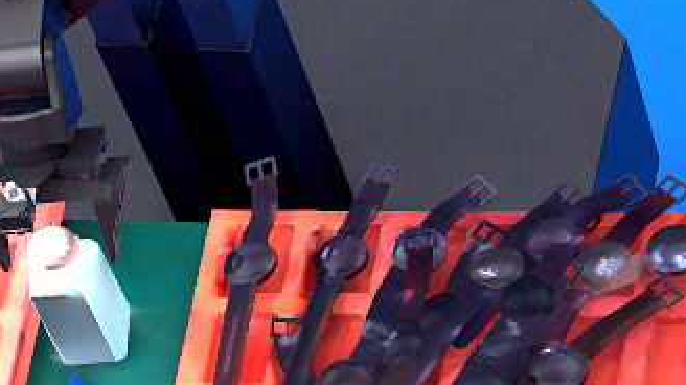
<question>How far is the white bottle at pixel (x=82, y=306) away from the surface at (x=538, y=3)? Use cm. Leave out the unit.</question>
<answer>92</answer>
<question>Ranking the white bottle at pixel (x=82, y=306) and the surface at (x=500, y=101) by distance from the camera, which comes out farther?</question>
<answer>surface at (x=500, y=101)</answer>
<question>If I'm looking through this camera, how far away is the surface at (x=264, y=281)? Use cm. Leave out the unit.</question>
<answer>317</answer>
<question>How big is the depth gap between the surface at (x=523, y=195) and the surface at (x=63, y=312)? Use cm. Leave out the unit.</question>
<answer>65</answer>
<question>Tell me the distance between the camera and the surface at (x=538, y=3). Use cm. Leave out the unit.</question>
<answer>391</answer>
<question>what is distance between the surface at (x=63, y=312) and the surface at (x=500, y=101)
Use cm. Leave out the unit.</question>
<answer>83</answer>
